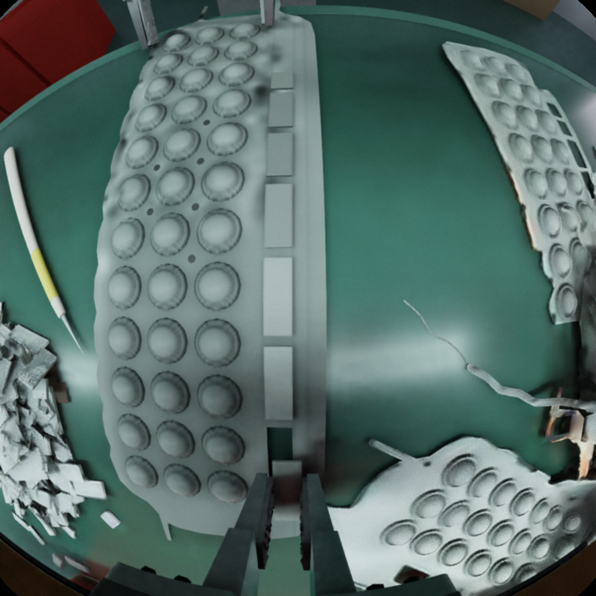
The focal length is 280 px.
Is the gray molded sheet at (x=152, y=380) less than 4.6 centimetres out from the lens? (yes/no) -> no
How far away does the spot at (x=465, y=532) sit from the point where this was shot? -> 10.2 centimetres
Quick one: depth of the spot at (x=515, y=312)? -> 11.2 centimetres
In this picture, how far from the camera is the spot at (x=374, y=364)? -> 11.2 centimetres
The spot at (x=430, y=34) is how far from the camera? -> 12.0 centimetres
Any idea how far the gray molded sheet at (x=152, y=380) is from the spot at (x=374, y=364)? -> 9.7 centimetres
From where this photo was taken, how far away is the spot at (x=106, y=195)? -> 11.5 centimetres
